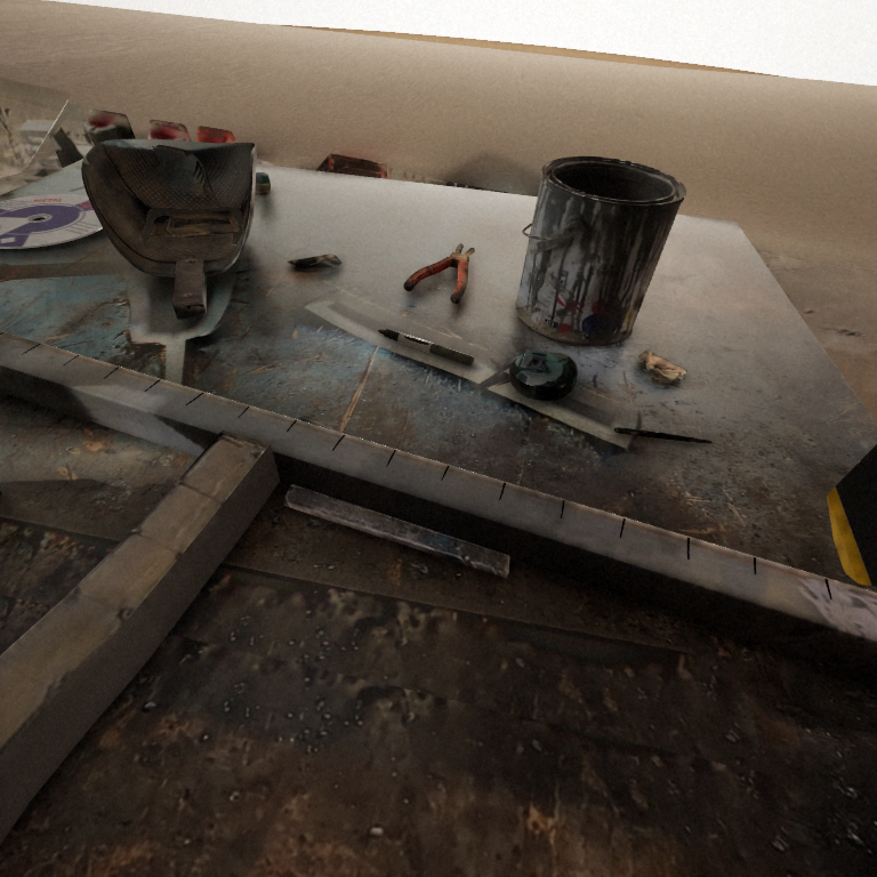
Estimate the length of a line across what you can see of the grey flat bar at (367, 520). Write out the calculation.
True size ≈ 21.4 cm
Endpoints: (286, 494), (509, 567)
Size in pixels = √((509 - 286)² + (567 - 494)²) = 235 px
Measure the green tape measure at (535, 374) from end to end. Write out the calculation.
True size ≈ 8.1 cm
Endpoints: (509, 372), (576, 379)
Size in pixels = √((576 - 509)² + (379 - 372)²) = 67 px
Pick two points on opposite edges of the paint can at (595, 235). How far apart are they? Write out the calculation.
True size ≈ 25.8 cm
Endpoints: (560, 341), (621, 159)
Size in pixels = √((621 - 560)² + (341 - 159)²) = 192 px
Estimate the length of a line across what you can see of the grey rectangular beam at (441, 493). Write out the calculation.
True size ≈ 6.0 cm
Endpoints: (430, 529), (451, 466)
Size in pixels = √((451 - 430)² + (529 - 466)²) = 66 px
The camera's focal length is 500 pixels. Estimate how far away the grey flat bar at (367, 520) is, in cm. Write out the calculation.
Depth = focal length × true size / size in pixels = 500 × 21.4 / 235 = 45.5 cm
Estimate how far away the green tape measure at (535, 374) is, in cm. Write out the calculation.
Depth = focal length × true size / size in pixels = 500 × 8.1 / 67 = 60.4 cm
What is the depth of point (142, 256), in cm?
75.8
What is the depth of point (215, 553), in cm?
41.2
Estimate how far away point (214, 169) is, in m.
0.915
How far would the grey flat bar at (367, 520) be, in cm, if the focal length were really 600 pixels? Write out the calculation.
Depth = focal length × true size / size in pixels = 600 × 21.4 / 235 = 54.6 cm
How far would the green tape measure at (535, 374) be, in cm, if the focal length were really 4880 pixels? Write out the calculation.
Depth = focal length × true size / size in pixels = 4880 × 8.1 / 67 = 590.0 cm
